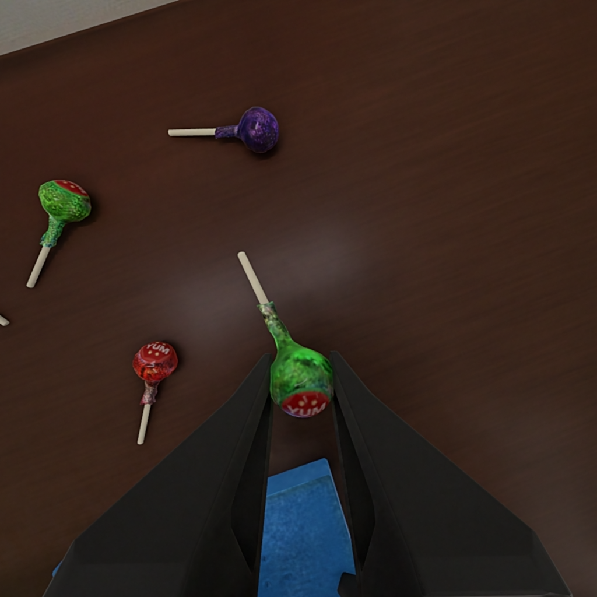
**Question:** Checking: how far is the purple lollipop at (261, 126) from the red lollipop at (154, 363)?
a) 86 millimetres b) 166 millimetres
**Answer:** b

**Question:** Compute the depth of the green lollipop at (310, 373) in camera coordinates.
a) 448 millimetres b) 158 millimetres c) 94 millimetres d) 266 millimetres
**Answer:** c

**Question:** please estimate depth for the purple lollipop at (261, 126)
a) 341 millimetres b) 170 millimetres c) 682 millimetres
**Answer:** b

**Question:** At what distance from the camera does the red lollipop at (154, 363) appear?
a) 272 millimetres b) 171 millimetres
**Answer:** b

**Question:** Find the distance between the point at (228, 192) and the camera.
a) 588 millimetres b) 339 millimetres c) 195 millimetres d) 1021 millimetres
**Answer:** c

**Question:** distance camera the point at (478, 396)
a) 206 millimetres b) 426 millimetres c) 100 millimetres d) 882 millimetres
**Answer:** a

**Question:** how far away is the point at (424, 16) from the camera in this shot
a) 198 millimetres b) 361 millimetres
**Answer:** a

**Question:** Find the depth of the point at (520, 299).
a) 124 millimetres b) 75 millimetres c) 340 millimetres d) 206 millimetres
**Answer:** d

